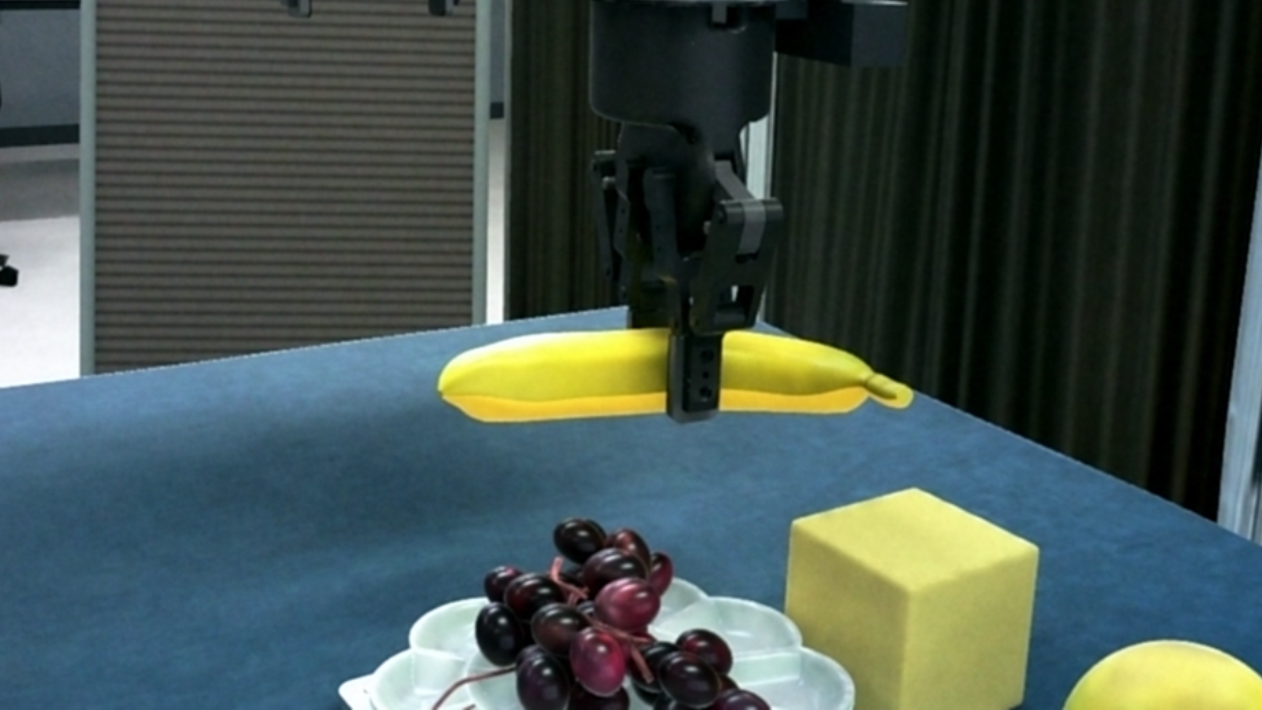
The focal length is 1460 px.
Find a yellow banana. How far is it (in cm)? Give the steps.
Position in the image: (569, 364)
Opposite edges: (552, 334), (558, 418)
Size in the image = √((558 − 552)² + (418 − 334)²) = 84 px
True size ≈ 3.5 cm
Depth = focal length × true size / size in the image = 1460 × 3.5 / 84 = 60.8 cm
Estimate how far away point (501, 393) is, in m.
0.56
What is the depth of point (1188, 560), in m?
0.72
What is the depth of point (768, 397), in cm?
61.9
